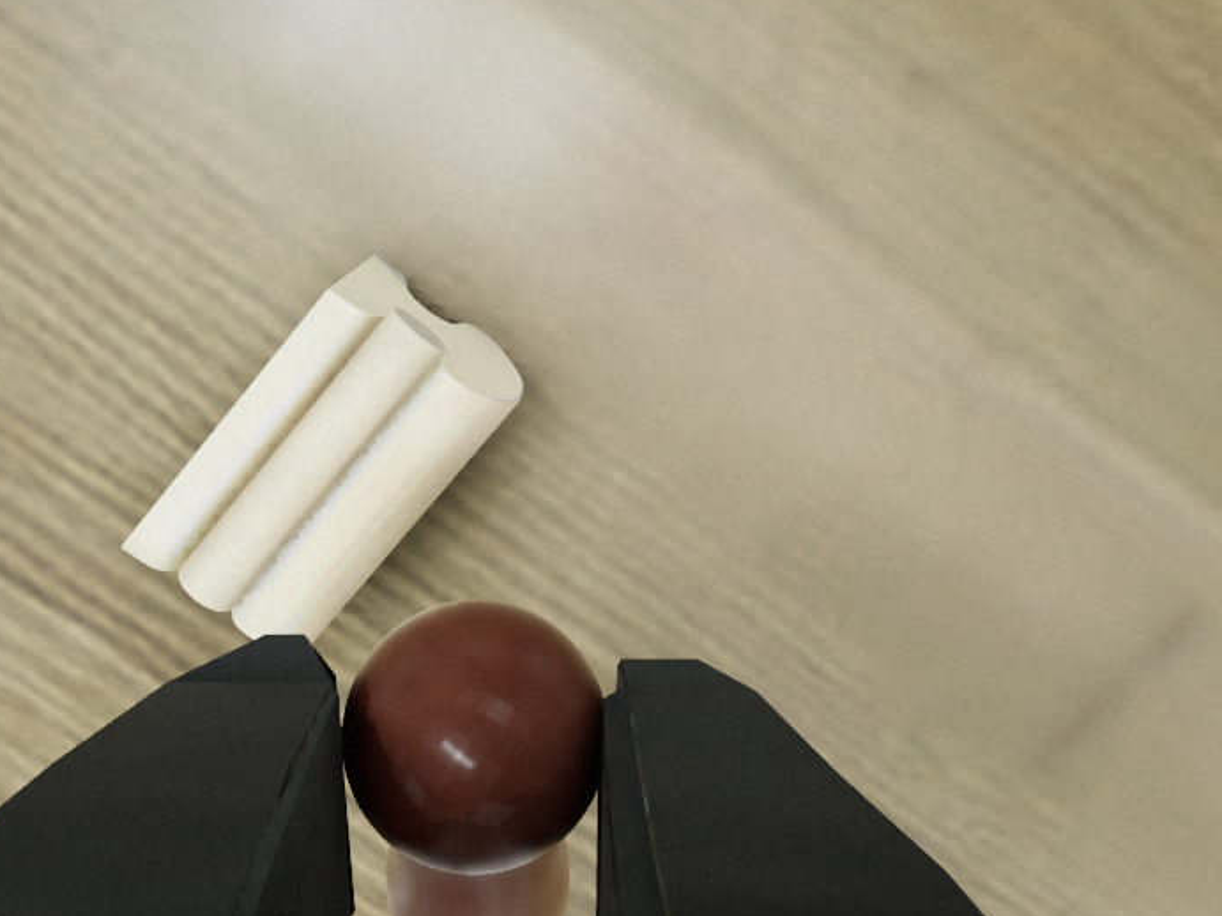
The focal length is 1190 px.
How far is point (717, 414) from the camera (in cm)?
18.9
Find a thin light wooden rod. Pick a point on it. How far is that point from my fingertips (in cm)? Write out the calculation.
Where the fingertips would meet: at (478, 784), depth ≈ 8.6 cm
Thin light wooden rod: at (368, 405), depth ≈ 15.4 cm
Ahead = object depth − fingertip depth = 15.4 − 8.6 = 6.8 cm
Right of the fingertips ≈ -1.8 cm
Down from the fingertips ≈ -2.9 cm
Distance = √(ahead² + right² + down²) = √(6.8² + (-1.8)² + (-2.9)²) = 7.6 cm
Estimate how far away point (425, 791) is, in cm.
7.3
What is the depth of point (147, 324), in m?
0.186
